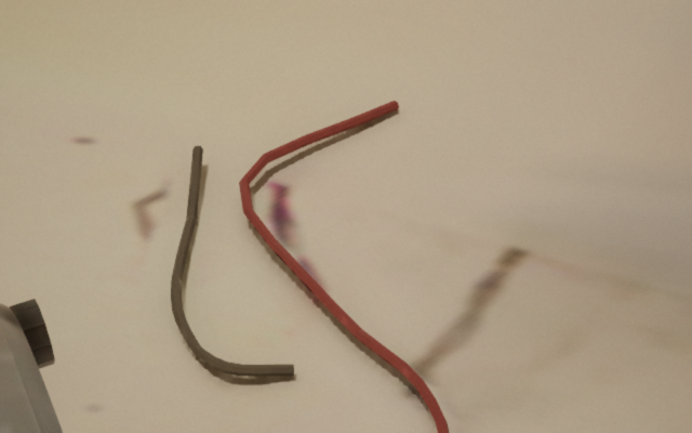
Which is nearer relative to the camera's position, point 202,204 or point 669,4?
point 202,204

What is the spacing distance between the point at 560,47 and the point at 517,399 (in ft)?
0.465

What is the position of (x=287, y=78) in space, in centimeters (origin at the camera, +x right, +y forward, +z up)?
(-1.5, 60.6, 3.5)

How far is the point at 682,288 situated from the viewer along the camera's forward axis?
1.677 feet

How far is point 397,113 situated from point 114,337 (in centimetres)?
10.3

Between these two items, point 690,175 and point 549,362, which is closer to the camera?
point 549,362

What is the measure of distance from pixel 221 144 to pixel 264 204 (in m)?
0.031

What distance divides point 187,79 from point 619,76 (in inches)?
4.30

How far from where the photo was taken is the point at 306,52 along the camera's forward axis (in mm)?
615

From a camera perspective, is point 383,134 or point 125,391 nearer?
point 125,391

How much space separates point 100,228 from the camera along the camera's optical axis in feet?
1.830

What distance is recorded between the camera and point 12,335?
0.362 meters

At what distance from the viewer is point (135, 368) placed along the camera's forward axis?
20.11 inches

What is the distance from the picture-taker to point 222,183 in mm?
568

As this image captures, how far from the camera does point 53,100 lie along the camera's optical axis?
0.611 meters

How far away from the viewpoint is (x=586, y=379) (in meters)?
0.489

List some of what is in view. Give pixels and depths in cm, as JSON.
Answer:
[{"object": "red wire", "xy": [258, 167], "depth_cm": 56.3}]

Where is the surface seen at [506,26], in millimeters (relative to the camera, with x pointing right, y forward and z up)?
(41, 614, 48)
